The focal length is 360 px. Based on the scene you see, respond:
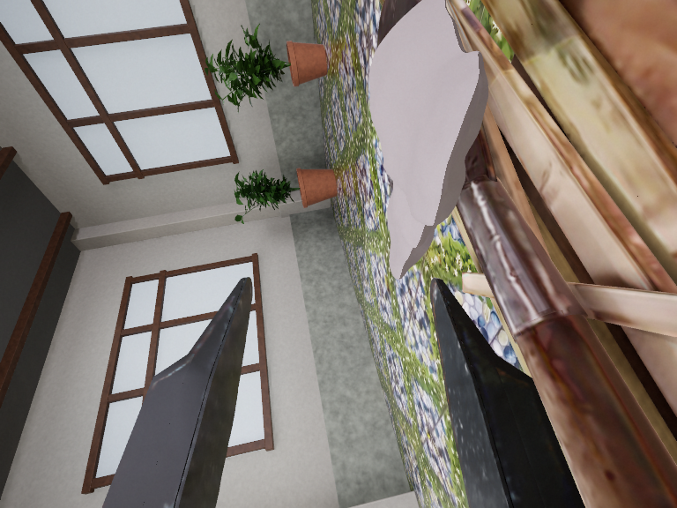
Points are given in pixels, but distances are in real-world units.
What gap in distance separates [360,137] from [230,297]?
6.501ft

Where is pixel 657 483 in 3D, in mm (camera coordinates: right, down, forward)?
(111, 80, 125)

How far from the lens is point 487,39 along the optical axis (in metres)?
0.241

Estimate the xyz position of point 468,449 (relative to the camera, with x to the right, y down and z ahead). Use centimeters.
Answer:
(2.6, 4.0, 7.3)

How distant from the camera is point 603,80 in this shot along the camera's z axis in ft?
0.548

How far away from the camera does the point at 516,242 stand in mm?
186

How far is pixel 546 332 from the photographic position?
0.160 metres

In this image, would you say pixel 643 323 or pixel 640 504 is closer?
pixel 640 504

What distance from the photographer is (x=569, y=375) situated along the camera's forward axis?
0.150m

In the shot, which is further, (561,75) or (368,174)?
(368,174)

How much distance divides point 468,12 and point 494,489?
300 millimetres

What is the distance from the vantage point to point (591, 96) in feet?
0.566

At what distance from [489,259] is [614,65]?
10.6 centimetres

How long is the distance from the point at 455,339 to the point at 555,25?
19.5 centimetres

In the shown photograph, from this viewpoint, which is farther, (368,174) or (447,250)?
(368,174)

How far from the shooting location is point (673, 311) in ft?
0.441

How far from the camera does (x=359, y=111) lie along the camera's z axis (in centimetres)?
186.4
